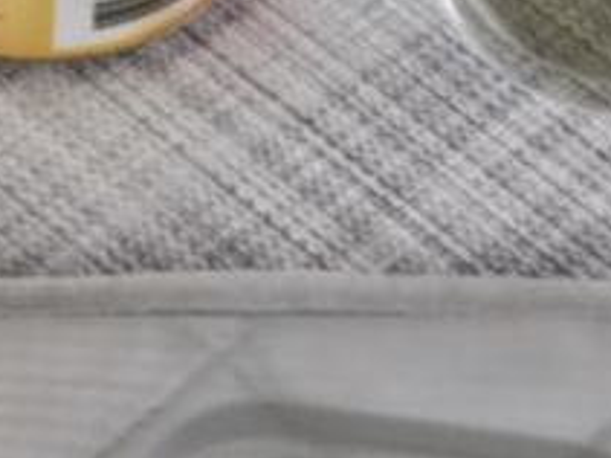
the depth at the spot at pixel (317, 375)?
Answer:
about 52.5 centimetres
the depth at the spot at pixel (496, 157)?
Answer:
about 57.5 centimetres
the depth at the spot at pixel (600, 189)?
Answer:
about 57.2 centimetres
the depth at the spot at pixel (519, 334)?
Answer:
about 53.5 centimetres
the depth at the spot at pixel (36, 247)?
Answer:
about 55.2 centimetres
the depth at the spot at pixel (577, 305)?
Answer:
about 54.2 centimetres
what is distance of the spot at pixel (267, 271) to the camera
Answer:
about 53.8 centimetres
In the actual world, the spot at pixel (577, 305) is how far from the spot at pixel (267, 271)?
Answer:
about 5.3 centimetres
